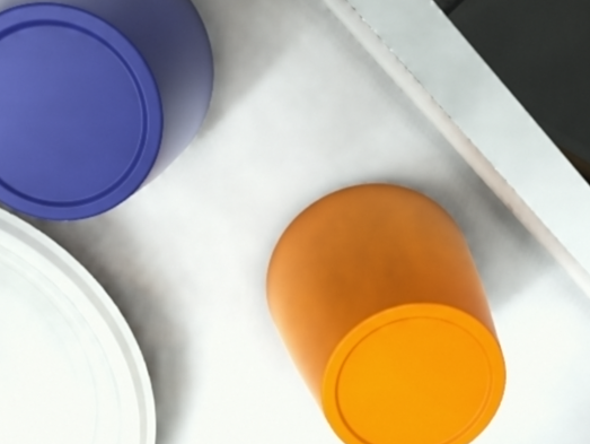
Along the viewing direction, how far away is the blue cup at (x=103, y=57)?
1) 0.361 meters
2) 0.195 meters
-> 2) 0.195 meters
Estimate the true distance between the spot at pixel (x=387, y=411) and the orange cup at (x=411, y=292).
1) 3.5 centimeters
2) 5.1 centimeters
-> 1) 3.5 centimeters
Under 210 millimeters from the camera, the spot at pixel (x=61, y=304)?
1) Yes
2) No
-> 2) No
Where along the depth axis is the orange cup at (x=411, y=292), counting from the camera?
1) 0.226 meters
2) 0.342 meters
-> 1) 0.226 meters
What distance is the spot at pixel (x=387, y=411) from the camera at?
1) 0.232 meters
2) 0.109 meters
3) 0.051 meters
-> 1) 0.232 meters
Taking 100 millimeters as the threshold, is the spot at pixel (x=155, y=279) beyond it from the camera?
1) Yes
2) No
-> 1) Yes
